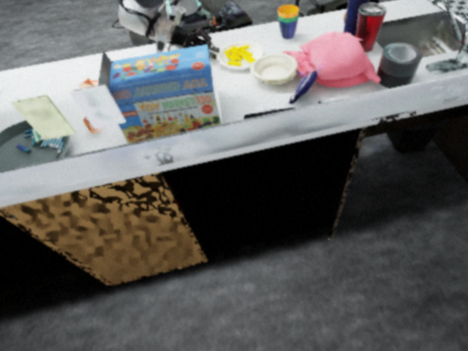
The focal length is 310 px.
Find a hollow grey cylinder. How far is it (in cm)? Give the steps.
Location: (403, 69)
Edge pixels: (381, 53), (418, 65)
Span in pixels = sqrt((418 - 381)^2 + (65 - 53)^2) = 39 px
Actual span ≈ 11.3 cm
Distance from the camera = focal length * actual span / span in pixels = 310 * 11.3 / 39 = 89.8 cm
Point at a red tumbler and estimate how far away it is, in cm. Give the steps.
Location: (370, 24)
Edge pixels: (356, 30), (378, 33)
Span in pixels = sqrt((378 - 356)^2 + (33 - 30)^2) = 22 px
Actual span ≈ 7.4 cm
Distance from the camera = focal length * actual span / span in pixels = 310 * 7.4 / 22 = 104.3 cm
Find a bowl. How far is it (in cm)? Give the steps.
Location: (278, 66)
Edge pixels: (250, 67), (296, 67)
Span in pixels = 296 - 250 = 46 px
Actual span ≈ 15.8 cm
Distance from the camera = focal length * actual span / span in pixels = 310 * 15.8 / 46 = 106.5 cm
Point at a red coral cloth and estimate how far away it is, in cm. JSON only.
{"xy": [328, 61], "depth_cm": 95.6}
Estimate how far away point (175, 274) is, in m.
1.51
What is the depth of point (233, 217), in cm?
122.8
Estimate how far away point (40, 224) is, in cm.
94.3
